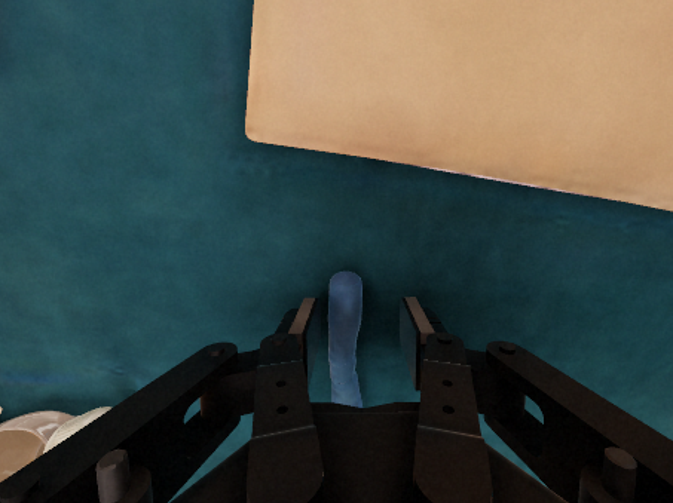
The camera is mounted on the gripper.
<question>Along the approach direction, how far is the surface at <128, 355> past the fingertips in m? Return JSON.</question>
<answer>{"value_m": 0.027}</answer>
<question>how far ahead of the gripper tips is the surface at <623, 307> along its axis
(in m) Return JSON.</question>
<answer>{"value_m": 0.021}</answer>
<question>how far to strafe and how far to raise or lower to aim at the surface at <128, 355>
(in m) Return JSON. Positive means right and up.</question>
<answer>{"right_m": -0.126, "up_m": -0.032}</answer>
